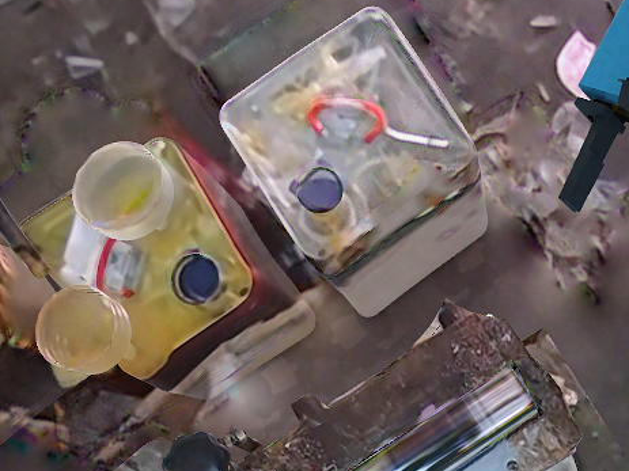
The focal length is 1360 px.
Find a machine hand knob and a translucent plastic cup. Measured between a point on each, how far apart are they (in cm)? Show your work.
Machine hand knob: pixel (200, 470), depth ~ 89.6 cm
Translucent plastic cup: pixel (120, 200), depth ~ 157.2 cm
Gap in the image plane ~ 27.7 cm
Depth gap = 157.2 - 89.6 = 67.6 cm
Distance = sqrt(gap in the image plane**2 + depth gap**2) = sqrt(27.7**2 + 67.6**2) = 73.1 cm
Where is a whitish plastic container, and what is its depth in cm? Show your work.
Location: (396, 198)
Edges: (281, 220), (450, 107)
Size in the image = sqrt((450 - 281)**2 + (220 - 107)**2) = 203 px
True size ~ 24.3 cm
Depth = focal length * true size / size in the image = 1360 * 24.3 / 203 = 162.8 cm
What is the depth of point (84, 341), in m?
1.53
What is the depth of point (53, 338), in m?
1.50
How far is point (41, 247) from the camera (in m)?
1.66
